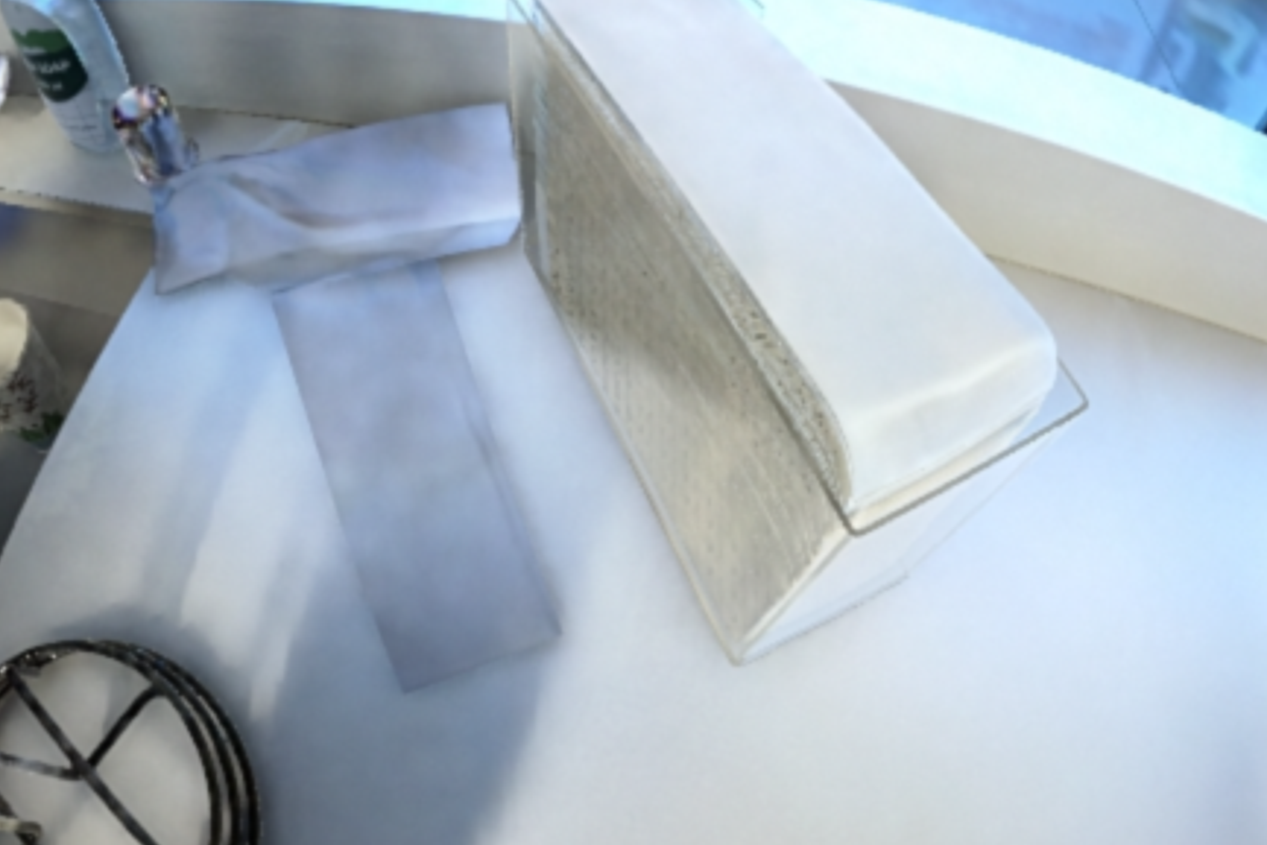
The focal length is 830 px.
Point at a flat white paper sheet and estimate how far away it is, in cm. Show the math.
Position in the image: (431, 507)
Endpoints: (332, 496), (496, 441)
Size in the image = √((496 - 332)² + (496 - 441)²) = 173 px
True size ≈ 8.5 cm
Depth = focal length · true size / size in the image = 830 · 8.5 / 173 = 40.8 cm
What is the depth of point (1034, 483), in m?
0.403
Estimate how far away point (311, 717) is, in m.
0.335
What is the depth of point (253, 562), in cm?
37.1
